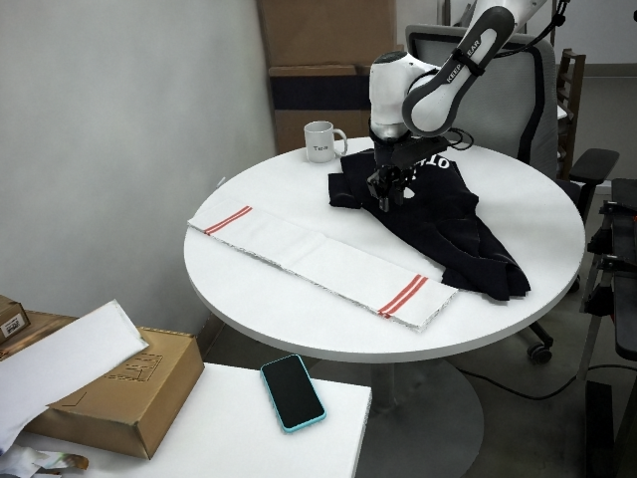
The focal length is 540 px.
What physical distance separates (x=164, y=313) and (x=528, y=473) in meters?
1.169

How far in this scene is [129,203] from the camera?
1513mm

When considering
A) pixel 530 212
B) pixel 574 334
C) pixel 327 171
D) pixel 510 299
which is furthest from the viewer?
pixel 574 334

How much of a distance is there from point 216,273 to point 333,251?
25.5 centimetres

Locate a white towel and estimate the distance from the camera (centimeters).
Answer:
(340,279), 109.2 centimeters

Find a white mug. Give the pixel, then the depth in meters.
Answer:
[325, 148], 1.526 meters

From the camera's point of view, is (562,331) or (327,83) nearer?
(562,331)

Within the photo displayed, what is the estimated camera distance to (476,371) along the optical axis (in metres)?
1.818

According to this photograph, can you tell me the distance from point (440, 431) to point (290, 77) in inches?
59.94

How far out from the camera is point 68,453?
0.790 meters

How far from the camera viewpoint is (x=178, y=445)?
80.8 centimetres

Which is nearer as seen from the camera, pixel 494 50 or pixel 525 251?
pixel 494 50

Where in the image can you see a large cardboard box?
(165, 369)

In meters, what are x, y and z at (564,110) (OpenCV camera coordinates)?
(0.931, -0.487, 2.054)

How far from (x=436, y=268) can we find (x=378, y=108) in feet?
1.142

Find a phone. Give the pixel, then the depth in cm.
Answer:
[287,380], 87.9 cm

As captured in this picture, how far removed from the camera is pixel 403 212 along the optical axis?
128.1 centimetres

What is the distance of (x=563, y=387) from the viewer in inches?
67.08

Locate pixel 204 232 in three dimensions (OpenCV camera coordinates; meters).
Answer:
(-0.271, -0.015, 1.292)

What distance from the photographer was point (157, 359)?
84.7cm

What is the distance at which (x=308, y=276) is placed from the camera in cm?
110.8
